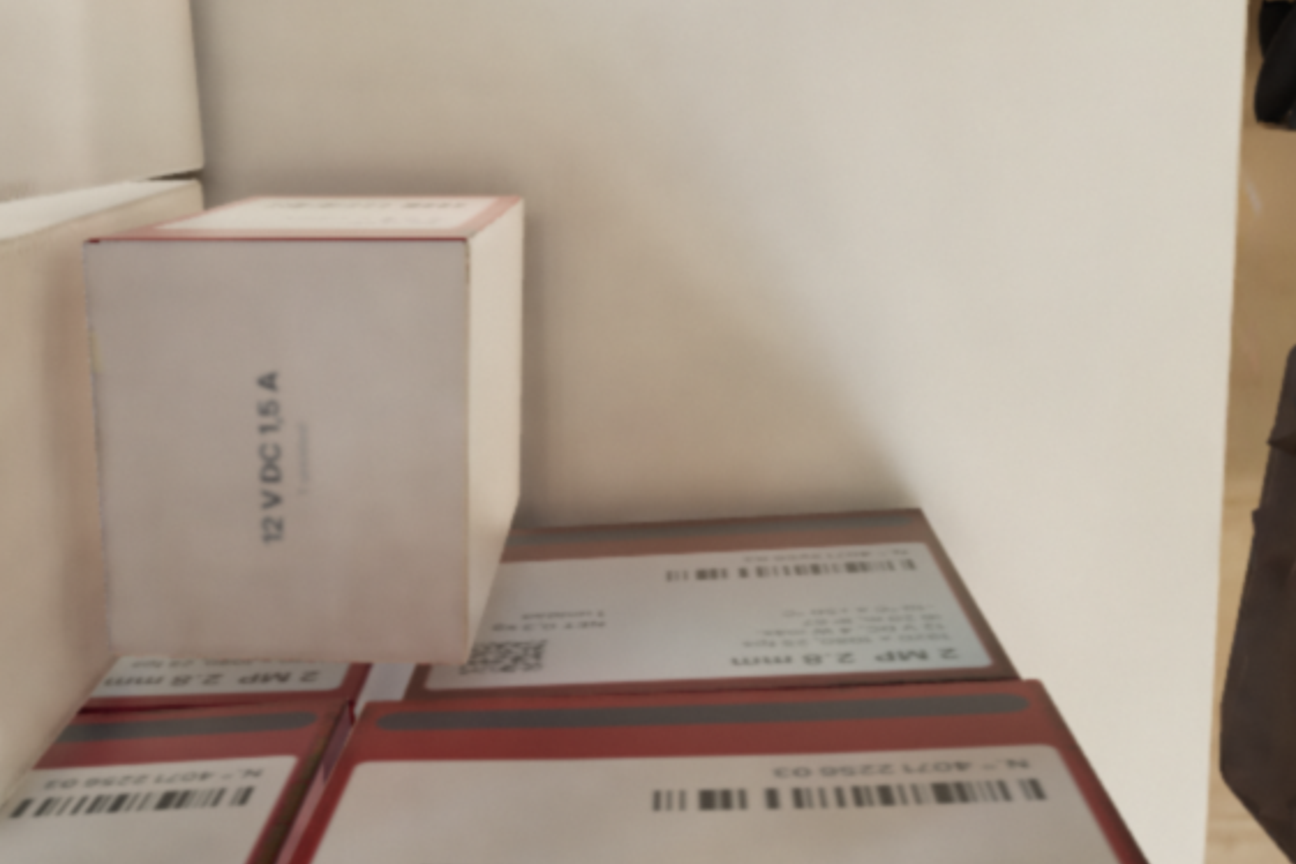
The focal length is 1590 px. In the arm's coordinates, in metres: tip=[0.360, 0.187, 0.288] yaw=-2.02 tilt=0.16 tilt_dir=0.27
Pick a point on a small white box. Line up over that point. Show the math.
Small white box: pixel (292, 423)
Where the gripper would land: (599, 192)
Gap right in the picture ≈ -0.042 m
Gap up in the picture ≈ -0.023 m
Picture right, in the arm's axes = (cos(yaw), sin(yaw)) = (cos(-2.02), sin(-2.02)) = (-0.434, -0.901)
Picture up, in the arm's axes = (-sin(yaw), cos(yaw)) = (0.901, -0.434)
Move = gap right × picture right + gap up × picture up = -0.042 × (-0.434, -0.901) + (-0.023) × (0.901, -0.434) = (-0.002, 0.048) m
Goal = tip + move = (0.360, 0.187) + (-0.002, 0.048) = (0.358, 0.235) m
Distance to move = √((-0.002)² + 0.048²) = 0.048 m
Lined up before moving (within 0.02 m)? 0.048 ≥ 0.02, so no
